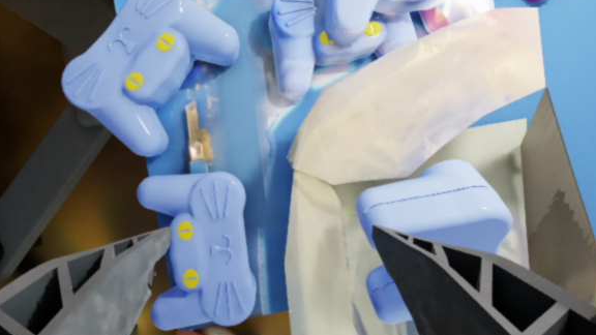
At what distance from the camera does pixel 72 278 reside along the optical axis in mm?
77

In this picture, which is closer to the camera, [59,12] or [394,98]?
[394,98]

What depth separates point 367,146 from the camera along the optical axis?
0.23m

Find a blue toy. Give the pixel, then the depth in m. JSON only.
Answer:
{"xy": [220, 242], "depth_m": 0.260}

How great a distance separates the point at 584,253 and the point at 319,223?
198 millimetres

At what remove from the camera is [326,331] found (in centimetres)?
25.3

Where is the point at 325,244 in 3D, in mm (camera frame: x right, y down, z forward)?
(19, 57, 258)

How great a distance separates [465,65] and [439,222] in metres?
0.11

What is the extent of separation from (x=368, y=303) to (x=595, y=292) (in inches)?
6.28

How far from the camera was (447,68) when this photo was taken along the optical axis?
9.14 inches

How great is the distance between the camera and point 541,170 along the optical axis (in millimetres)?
295

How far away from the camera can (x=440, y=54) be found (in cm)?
23.6

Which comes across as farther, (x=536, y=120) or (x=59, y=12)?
(x=59, y=12)

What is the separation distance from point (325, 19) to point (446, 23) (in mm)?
104

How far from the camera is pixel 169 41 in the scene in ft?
0.78

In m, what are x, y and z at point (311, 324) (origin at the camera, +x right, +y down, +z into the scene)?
(0.009, 0.111, 0.248)

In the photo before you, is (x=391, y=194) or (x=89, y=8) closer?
(x=391, y=194)

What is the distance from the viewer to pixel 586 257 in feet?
0.91
